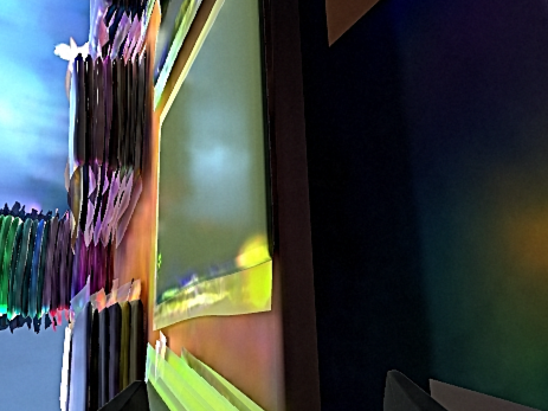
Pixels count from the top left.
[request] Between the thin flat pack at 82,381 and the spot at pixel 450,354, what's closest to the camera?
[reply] The spot at pixel 450,354 is closer to the camera.
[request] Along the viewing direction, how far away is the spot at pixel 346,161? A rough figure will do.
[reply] About 64 cm from the camera.
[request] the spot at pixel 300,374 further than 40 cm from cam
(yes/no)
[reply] No
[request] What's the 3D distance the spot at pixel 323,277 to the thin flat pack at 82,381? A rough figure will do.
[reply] 41 cm or so.
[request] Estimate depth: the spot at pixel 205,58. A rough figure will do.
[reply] Somewhere near 40 cm.
